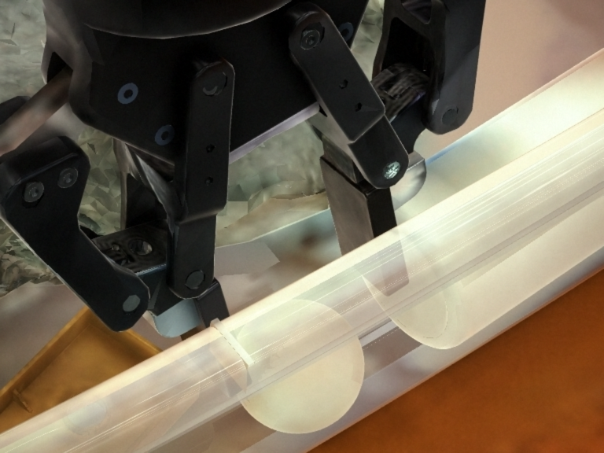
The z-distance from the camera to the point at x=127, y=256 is 534 mm.
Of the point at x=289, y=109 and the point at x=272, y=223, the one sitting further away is the point at x=272, y=223.
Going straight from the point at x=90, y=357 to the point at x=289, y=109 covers 117 mm.
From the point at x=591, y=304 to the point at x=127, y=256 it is 161 mm.
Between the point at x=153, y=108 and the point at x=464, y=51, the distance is 87 mm.
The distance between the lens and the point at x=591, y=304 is 636 mm.
